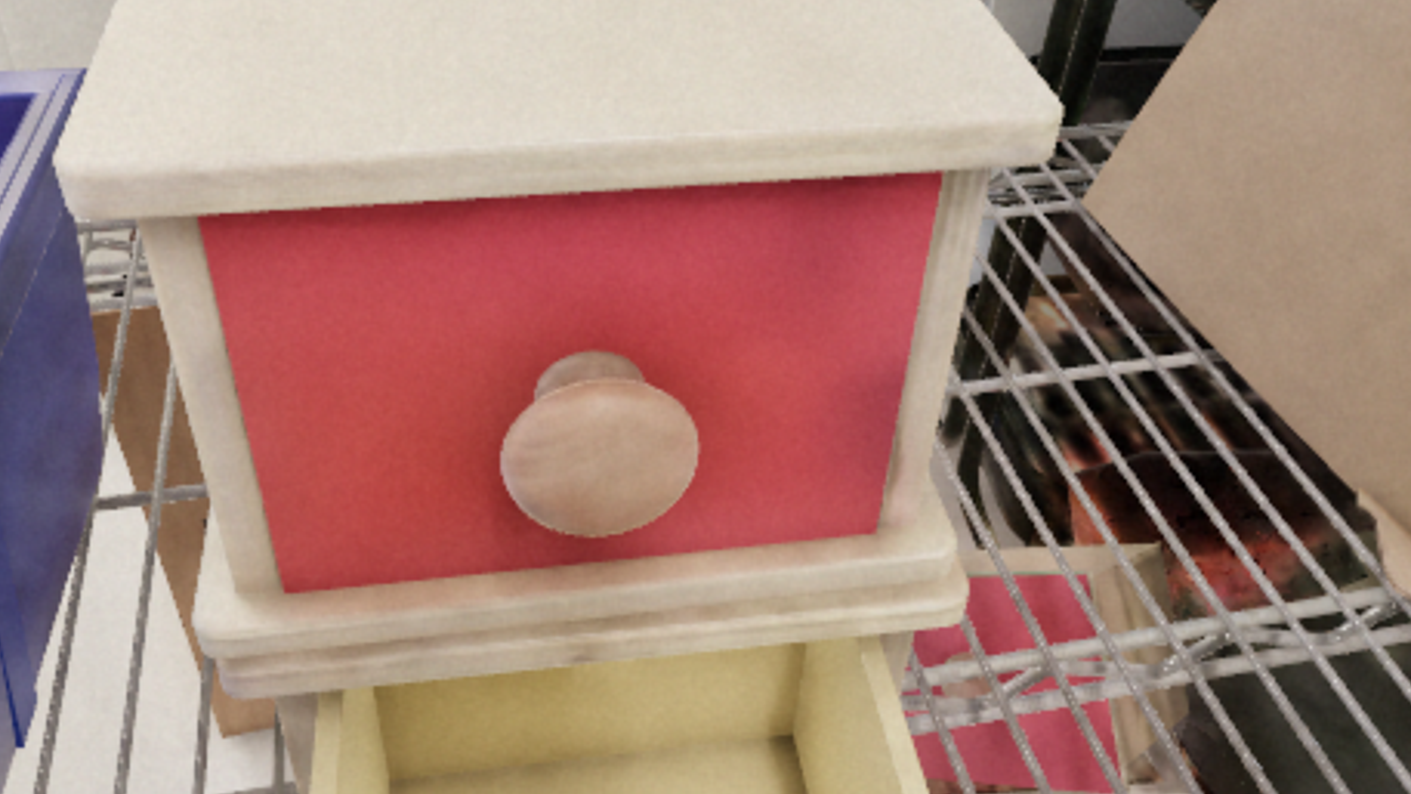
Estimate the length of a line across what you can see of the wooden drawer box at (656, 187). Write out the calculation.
Actual size ≈ 14.0 cm
Edges: (142, 243), (1055, 144)
Size in the image = sqrt((1055 - 142)^2 + (243 - 144)^2) = 918 px
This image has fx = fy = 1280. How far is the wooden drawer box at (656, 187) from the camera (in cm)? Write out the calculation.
Distance from the camera = focal length * actual size / size in the image = 1280 * 14.0 / 918 = 19.5 cm
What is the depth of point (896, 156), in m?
0.196
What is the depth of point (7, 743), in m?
0.331
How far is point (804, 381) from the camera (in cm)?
23.0
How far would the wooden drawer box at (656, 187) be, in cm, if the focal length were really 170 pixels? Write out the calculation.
Distance from the camera = focal length * actual size / size in the image = 170 * 14.0 / 918 = 2.6 cm
